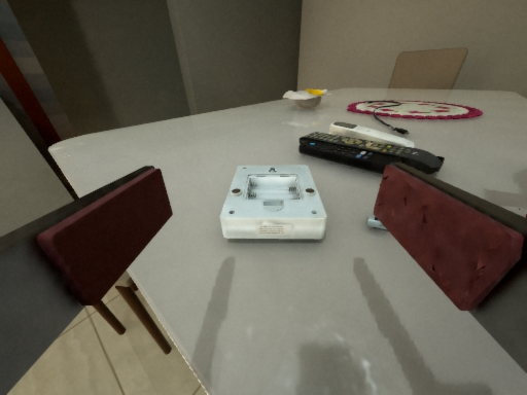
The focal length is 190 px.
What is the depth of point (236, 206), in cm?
15.8
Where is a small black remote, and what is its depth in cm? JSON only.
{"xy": [340, 154], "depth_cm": 27.6}
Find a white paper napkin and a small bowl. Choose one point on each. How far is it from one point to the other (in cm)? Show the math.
White paper napkin: pixel (288, 94), depth ≈ 70.5 cm
Small bowl: pixel (305, 104), depth ≈ 68.5 cm
Difference in the image plane ≈ 7.3 cm
Depth difference = 70.5 − 68.5 = 2.0 cm
Straight-line distance = √(difference in the image plane² + depth difference²) = √(7.3² + 2.0²) = 7.6 cm
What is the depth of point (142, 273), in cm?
14.0
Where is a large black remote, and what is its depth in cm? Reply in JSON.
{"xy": [422, 164], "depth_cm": 24.6}
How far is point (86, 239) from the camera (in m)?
0.045
